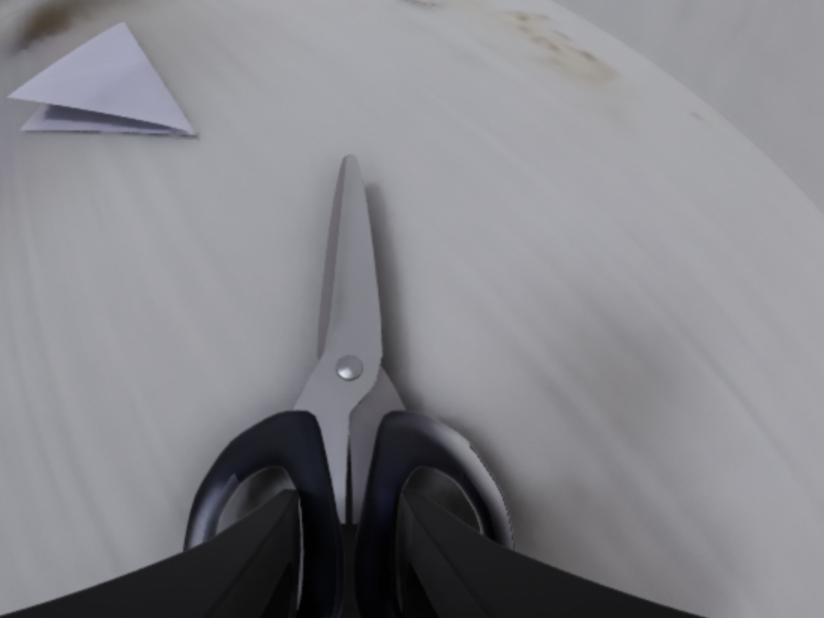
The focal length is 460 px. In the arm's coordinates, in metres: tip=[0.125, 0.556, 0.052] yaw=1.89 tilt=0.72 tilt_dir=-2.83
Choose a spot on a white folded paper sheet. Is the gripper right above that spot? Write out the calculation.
White folded paper sheet: pixel (102, 102)
Where the gripper would land: (349, 519)
Offset right in the picture ≈ -0.101 m
Offset up in the picture ≈ 0.143 m
Picture right, in the arm's axes = (cos(yaw), sin(yaw)) = (cos(1.89), sin(1.89)) = (-0.314, 0.949)
Picture up, in the arm's axes = (-sin(yaw), cos(yaw)) = (-0.949, -0.314)
Move = offset right × picture right + offset up × picture up = -0.101 × (-0.314, 0.949) + 0.143 × (-0.949, -0.314) = (-0.104, -0.141) m
Target = tip + move = (0.125, 0.556) + (-0.104, -0.141) = (0.021, 0.415) m
Length of the move = √((-0.104)² + (-0.141)²) = 0.175 m
Lined up (within 0.02 m)? 0.175 ≥ 0.02, so no
